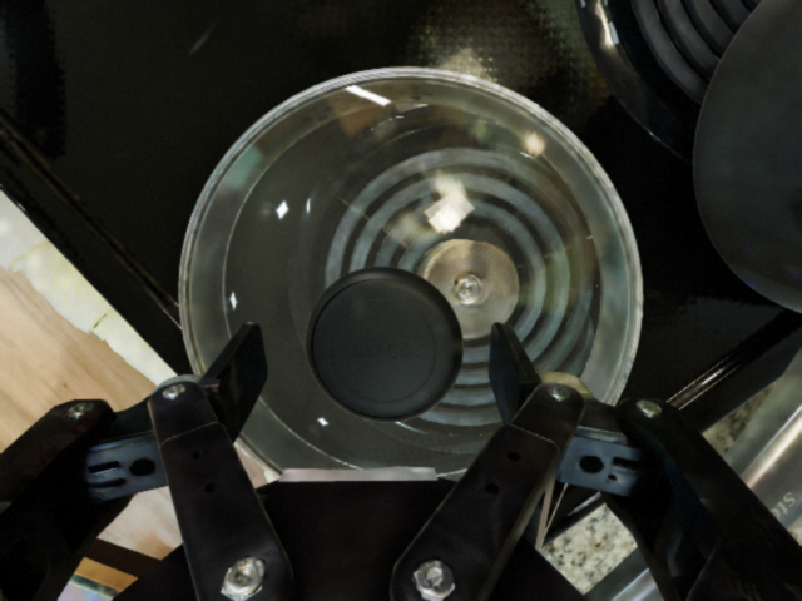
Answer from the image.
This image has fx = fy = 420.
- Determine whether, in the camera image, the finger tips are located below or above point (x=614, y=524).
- Above.
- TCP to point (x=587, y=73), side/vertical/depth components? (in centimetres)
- 10.0 centimetres right, then 9.3 centimetres up, then 9.9 centimetres forward.
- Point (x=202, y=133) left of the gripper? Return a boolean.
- True
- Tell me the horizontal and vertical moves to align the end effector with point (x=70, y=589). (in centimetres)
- 28.4 centimetres left, then 31.0 centimetres down.
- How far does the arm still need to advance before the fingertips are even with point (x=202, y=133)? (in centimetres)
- ~9.3 centimetres.
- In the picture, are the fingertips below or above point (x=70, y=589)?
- Above.
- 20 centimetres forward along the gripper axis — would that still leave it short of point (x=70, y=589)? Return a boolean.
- False
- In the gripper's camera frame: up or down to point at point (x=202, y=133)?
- Up.
